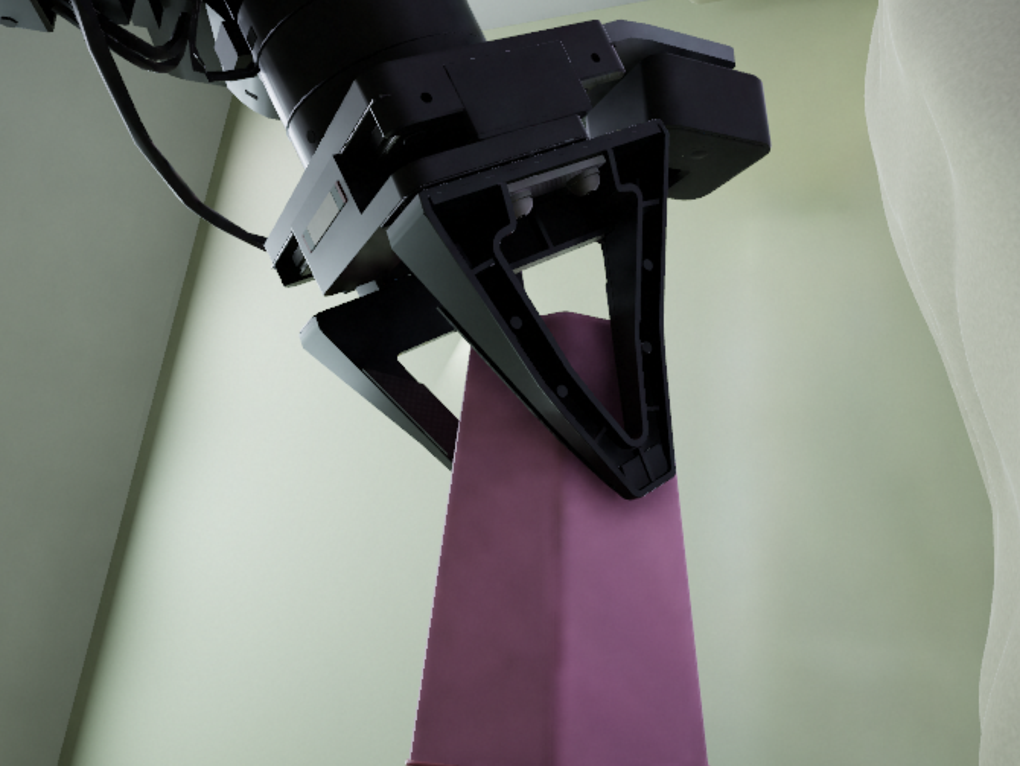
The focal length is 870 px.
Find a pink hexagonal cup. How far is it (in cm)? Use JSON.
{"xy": [516, 628], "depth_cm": 17.9}
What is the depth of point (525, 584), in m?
0.18
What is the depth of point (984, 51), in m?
0.98
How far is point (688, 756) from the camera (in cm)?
17.7
